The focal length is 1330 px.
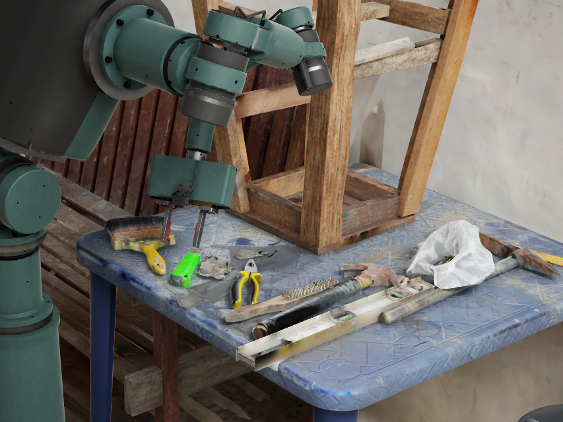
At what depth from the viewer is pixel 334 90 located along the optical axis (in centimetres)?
234.6

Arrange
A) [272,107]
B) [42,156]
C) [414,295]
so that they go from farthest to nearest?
[272,107] > [414,295] > [42,156]

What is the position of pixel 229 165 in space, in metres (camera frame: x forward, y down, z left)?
(2.379, -0.081, 0.093)

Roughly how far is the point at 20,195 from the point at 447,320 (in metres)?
0.756

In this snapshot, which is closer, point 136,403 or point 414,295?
point 414,295

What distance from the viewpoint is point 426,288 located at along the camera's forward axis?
7.807ft

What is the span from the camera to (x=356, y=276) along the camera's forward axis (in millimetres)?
2452

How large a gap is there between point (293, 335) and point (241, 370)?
775 mm

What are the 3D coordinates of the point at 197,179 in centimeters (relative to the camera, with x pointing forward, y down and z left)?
(239.0, -5.6, 15.2)

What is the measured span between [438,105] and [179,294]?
640 millimetres

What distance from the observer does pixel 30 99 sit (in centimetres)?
204.6

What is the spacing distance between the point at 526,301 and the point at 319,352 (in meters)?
0.433

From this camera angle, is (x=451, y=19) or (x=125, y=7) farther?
(x=451, y=19)

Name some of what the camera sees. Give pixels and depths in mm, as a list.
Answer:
- spirit level (303, 339): 2167 mm
- green utility knife (193, 260): 2454 mm

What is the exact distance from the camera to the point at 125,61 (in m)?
1.970

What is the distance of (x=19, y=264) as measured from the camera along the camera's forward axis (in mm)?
2185

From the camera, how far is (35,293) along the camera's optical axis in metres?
2.228

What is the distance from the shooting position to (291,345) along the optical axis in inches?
84.65
